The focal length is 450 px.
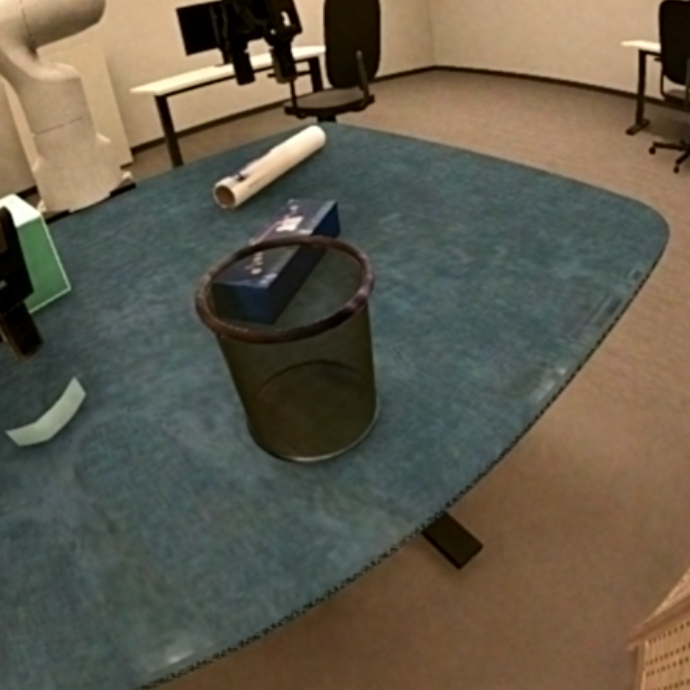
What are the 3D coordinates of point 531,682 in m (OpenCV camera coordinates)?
(0.381, 0.663, 0.652)

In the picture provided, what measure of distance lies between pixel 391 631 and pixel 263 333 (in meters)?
0.846

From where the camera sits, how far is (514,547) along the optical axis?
2.900ft

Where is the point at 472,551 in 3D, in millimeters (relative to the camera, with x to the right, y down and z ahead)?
(278, 443, 864)

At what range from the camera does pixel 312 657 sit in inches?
29.26

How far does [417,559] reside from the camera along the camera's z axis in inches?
35.24

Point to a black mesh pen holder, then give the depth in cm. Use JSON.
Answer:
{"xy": [294, 305], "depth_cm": 27.5}

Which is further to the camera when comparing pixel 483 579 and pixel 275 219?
pixel 483 579

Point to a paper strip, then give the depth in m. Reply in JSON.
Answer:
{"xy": [56, 414], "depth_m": 0.266}

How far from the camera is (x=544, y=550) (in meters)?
0.865

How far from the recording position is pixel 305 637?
77.7 cm

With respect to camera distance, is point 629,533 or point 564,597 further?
point 629,533

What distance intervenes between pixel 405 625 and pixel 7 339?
874 mm

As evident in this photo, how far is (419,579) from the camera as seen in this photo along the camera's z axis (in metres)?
0.859

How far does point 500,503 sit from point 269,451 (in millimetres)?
886

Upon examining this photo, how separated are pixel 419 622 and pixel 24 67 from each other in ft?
3.948

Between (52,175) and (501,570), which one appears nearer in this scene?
(52,175)

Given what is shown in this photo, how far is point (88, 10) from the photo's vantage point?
44.0 cm

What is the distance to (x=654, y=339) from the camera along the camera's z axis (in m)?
1.272
